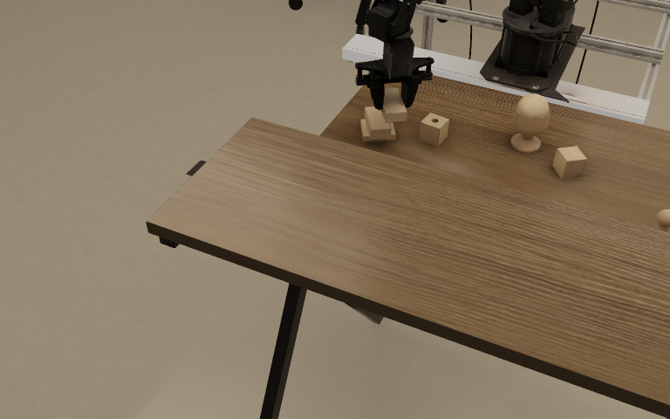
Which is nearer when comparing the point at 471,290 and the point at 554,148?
the point at 471,290

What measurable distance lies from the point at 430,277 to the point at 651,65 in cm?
82.5

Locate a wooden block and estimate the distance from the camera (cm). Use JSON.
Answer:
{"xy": [392, 113], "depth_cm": 96.8}

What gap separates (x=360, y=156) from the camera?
0.786 metres

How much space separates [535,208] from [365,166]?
17.7 centimetres

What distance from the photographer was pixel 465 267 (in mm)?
660

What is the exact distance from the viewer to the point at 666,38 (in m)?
1.340

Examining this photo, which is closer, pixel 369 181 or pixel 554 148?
pixel 369 181

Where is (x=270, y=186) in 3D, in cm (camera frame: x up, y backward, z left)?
(2.3, -74.7, 6.6)

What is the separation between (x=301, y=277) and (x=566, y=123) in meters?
0.587

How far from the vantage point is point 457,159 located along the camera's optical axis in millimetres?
1006

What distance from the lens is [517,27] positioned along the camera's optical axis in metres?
1.137

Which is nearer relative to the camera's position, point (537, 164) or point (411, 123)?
point (537, 164)

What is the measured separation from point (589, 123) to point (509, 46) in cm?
19.1

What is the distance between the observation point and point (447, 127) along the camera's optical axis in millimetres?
1031

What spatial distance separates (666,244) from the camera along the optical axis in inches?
26.91

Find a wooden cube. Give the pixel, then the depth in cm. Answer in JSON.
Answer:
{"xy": [576, 162], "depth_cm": 95.8}

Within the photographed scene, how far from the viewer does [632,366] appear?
57.8cm

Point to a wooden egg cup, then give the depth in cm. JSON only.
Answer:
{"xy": [529, 141], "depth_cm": 101.8}

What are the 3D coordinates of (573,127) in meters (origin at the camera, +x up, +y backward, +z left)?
(0.119, -1.066, -0.344)
